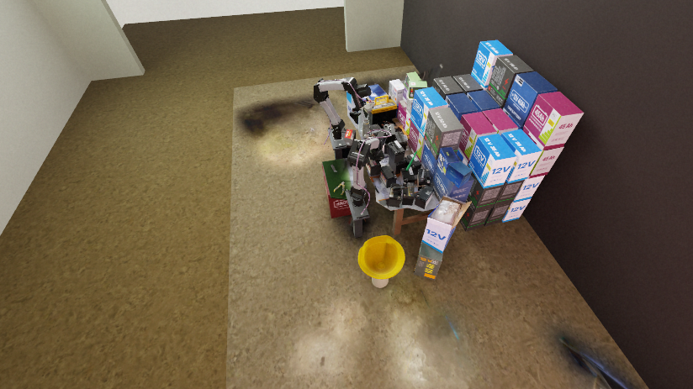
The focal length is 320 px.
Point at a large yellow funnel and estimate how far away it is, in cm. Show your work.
Position in the image: (382, 254)
Opposite edges: (365, 242), (397, 273)
Span in the image = sqrt((397 - 365)^2 + (273 - 242)^2) = 45 px
Actual span ≈ 25.4 cm
Distance from the camera = focal length * actual span / span in the image = 320 * 25.4 / 45 = 180.6 cm
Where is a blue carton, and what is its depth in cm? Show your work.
Position in the image: (422, 107)
Opposite edges: (412, 122), (436, 91)
Span in the image = sqrt((436 - 412)^2 + (122 - 91)^2) = 39 px
Actual span ≈ 25.1 cm
Distance from the camera = focal length * actual span / span in the image = 320 * 25.1 / 39 = 205.9 cm
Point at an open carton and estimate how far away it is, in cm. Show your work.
Position in the image: (439, 242)
Opposite edges: (428, 245), (455, 199)
Span in the image = sqrt((455 - 428)^2 + (245 - 199)^2) = 53 px
Actual span ≈ 31.1 cm
Distance from the camera = focal length * actual span / span in the image = 320 * 31.1 / 53 = 187.8 cm
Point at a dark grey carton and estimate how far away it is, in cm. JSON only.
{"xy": [443, 130], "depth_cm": 171.7}
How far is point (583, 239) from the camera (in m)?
1.835
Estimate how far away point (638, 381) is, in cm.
163.3
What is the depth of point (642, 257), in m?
1.515
